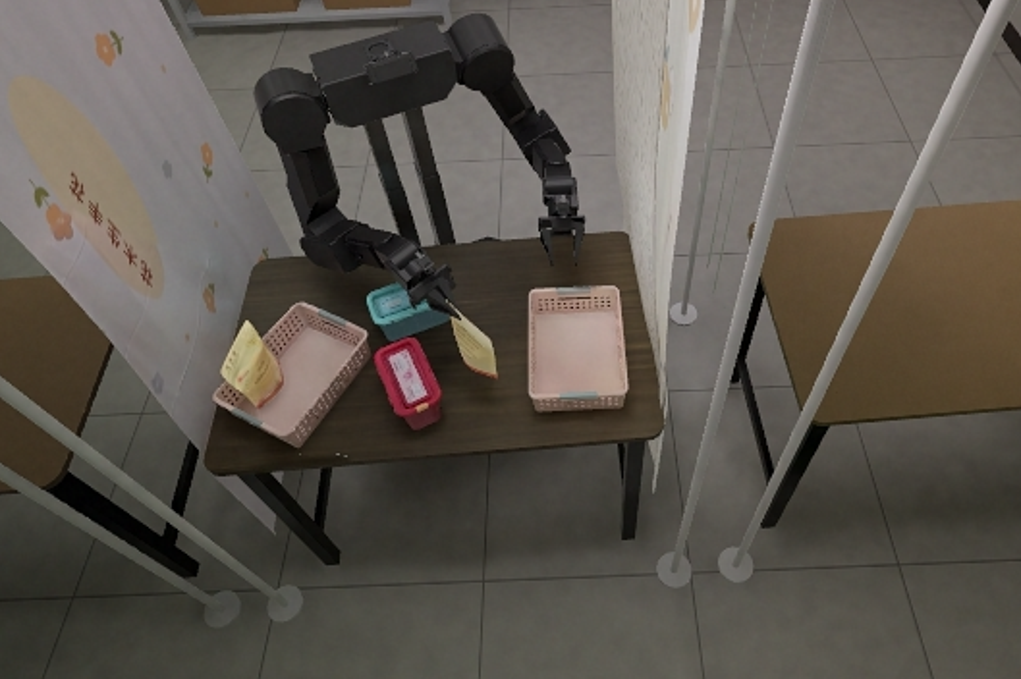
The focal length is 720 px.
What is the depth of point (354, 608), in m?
2.057
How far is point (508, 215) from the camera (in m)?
2.979
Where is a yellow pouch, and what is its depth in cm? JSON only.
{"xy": [248, 377], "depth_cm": 154.1}
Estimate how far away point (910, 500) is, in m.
2.193
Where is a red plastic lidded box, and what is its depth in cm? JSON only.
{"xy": [417, 392], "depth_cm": 152.0}
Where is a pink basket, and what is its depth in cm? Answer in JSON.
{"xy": [589, 338], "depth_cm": 170.0}
